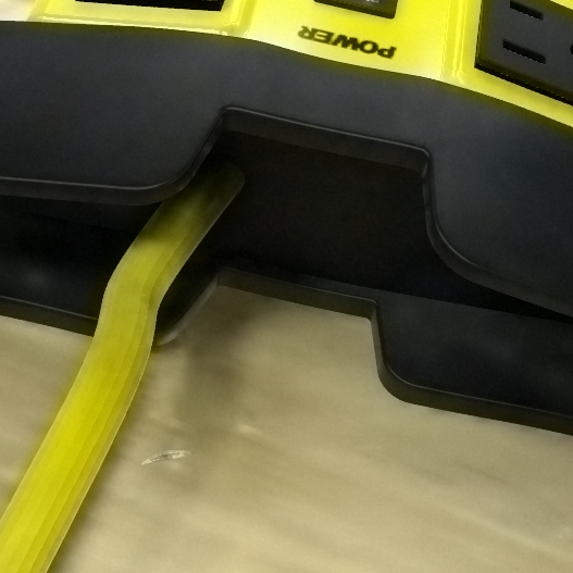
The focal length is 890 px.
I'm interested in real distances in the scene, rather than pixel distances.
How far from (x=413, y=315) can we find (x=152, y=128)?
63 mm

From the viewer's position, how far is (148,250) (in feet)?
0.492

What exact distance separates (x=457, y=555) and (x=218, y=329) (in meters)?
0.062

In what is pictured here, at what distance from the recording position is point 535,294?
13.5cm

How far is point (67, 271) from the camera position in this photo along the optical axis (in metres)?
0.169

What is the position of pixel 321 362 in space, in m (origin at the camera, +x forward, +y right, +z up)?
(0.172, 0.007, -0.015)

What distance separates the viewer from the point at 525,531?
0.506 ft

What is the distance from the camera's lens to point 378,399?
0.168 m

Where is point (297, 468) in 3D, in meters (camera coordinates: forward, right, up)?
(0.157, 0.002, -0.033)

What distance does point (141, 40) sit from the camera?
0.503ft

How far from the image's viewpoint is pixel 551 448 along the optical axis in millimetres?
165

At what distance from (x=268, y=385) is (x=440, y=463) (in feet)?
0.116

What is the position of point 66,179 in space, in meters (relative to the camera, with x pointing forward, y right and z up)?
(0.136, -0.033, 0.016)

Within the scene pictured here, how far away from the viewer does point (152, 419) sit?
16.0 centimetres

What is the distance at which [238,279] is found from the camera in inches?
6.91
